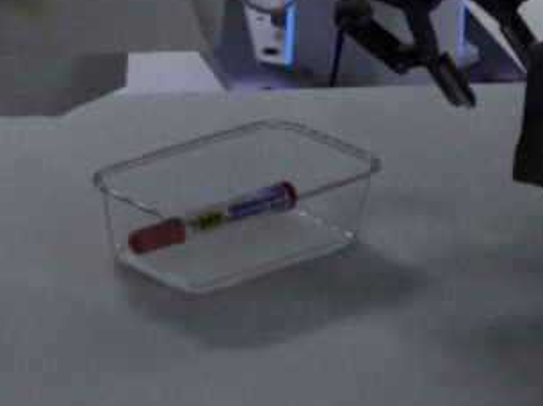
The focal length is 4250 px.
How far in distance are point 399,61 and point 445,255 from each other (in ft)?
0.438

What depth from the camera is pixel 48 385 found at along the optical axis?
8.397 ft

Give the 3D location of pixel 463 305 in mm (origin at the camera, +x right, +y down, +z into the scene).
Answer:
(122, 65, 2698)

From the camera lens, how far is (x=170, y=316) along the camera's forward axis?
8.733 ft

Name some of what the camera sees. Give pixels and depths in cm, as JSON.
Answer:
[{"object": "clear container", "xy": [170, 189], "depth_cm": 277.6}]

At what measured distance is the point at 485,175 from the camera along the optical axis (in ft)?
9.522

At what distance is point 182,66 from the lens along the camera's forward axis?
11.375ft

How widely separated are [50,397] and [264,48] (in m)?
0.959

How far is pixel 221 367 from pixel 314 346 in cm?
6.8

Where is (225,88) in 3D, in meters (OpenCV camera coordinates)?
(-0.037, -0.092, 3.424)

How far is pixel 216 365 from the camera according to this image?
2.597 m

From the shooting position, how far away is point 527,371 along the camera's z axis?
261.1 cm

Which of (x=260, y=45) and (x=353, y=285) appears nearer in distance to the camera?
(x=353, y=285)

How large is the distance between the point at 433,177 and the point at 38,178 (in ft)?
0.884

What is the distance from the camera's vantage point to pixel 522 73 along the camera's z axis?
136.54 inches

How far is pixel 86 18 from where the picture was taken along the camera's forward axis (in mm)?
2408
